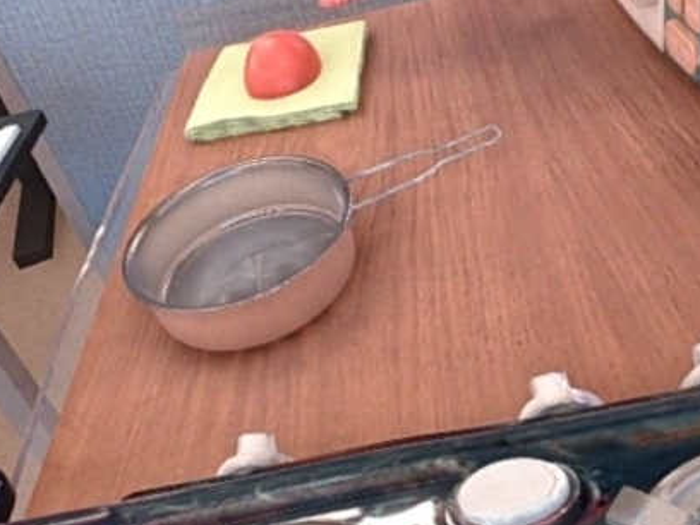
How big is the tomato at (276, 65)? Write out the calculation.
True size ≈ 4.7 cm
Endpoints: (244, 65), (322, 65)
Apparent size = 322 − 244 = 78 px
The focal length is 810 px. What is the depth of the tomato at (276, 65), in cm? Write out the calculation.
Depth = focal length × true size / apparent size = 810 × 4.7 / 78 = 48.8 cm
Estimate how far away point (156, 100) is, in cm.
50.9
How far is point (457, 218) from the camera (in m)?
0.36
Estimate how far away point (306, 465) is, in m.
0.22
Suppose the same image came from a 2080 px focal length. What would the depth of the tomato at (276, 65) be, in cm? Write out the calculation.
Depth = focal length × true size / apparent size = 2080 × 4.7 / 78 = 125.3 cm
